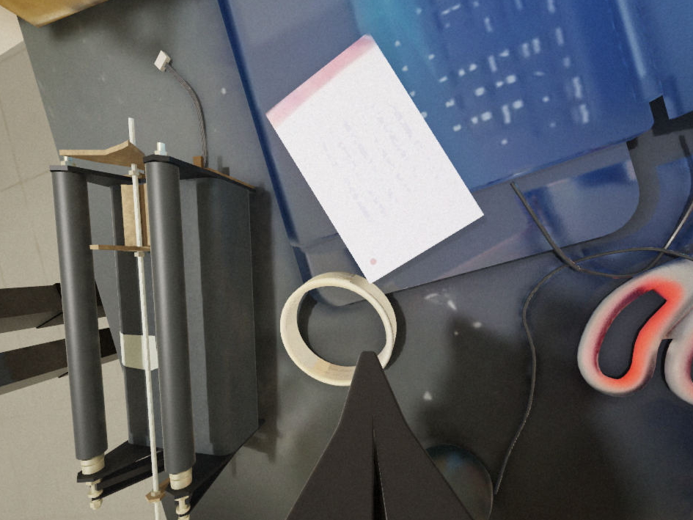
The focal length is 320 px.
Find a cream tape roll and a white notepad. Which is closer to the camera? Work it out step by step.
Cream tape roll: at (301, 358), depth ≈ 25.2 cm
White notepad: at (369, 204), depth ≈ 21.1 cm
Depths: 21.1 < 25.2
Answer: white notepad
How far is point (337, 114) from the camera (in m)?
0.21
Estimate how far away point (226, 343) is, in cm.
23.0
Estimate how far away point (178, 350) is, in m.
0.19
